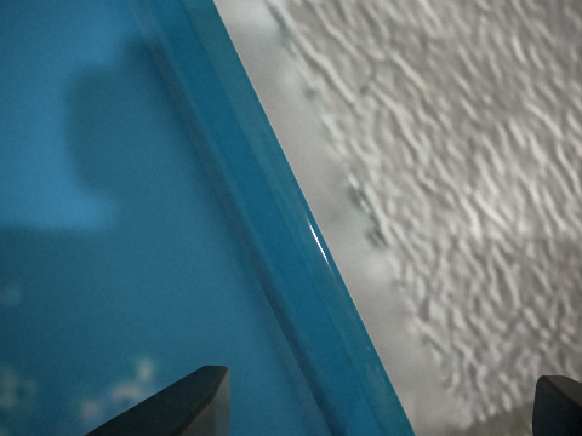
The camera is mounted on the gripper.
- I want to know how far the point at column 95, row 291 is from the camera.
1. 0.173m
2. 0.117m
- 1
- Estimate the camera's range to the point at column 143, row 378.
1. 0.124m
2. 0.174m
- 2
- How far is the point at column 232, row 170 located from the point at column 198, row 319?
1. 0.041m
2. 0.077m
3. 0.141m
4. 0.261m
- 1
